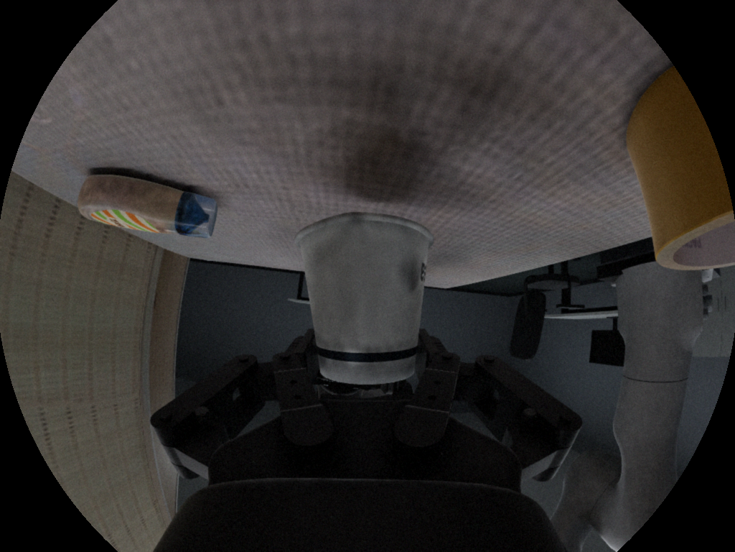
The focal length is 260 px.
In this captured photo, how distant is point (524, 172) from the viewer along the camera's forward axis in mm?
119

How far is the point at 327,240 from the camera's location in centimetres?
10.9

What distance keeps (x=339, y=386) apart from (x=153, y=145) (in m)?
0.334

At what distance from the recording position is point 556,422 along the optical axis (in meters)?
0.053

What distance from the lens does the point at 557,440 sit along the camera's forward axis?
5.0cm

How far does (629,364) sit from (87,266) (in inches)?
34.17

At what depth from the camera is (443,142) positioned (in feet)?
0.364

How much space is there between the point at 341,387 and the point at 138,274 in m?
0.514

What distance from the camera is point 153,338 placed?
0.506 m

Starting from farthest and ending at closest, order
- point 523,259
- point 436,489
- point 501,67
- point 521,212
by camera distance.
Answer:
point 523,259
point 521,212
point 501,67
point 436,489

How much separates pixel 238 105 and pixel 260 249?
1.057ft

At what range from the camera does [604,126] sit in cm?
6.4

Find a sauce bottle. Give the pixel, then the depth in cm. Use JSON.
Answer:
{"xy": [105, 204], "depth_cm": 12.0}

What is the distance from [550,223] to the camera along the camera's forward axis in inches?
6.81

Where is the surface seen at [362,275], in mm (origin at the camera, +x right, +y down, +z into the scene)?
(-2, 0, 106)

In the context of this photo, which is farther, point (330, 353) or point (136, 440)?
point (136, 440)

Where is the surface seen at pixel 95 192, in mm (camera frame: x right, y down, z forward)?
(-219, -67, 113)
